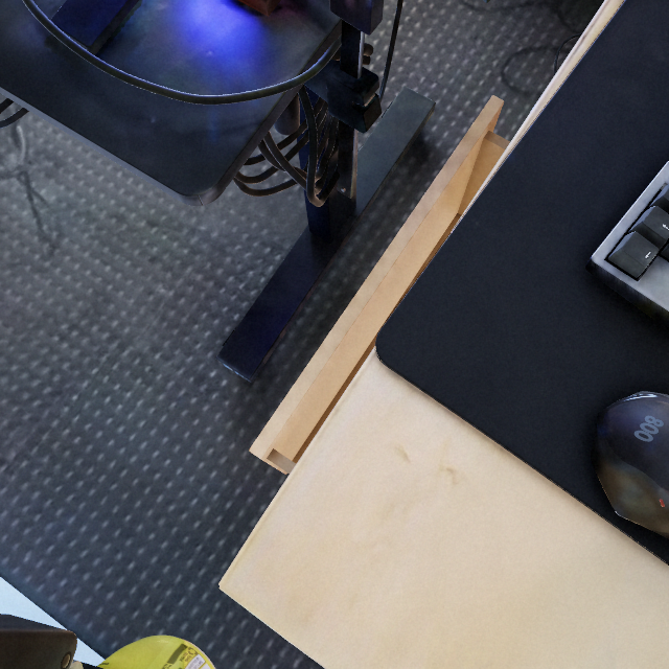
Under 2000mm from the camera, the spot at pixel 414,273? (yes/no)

Yes.

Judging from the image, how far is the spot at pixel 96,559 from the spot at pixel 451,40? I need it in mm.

1171mm.

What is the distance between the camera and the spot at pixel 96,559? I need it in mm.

1049mm.

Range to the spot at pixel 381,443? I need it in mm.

335mm.

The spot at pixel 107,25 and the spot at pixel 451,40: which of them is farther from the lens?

The spot at pixel 451,40.

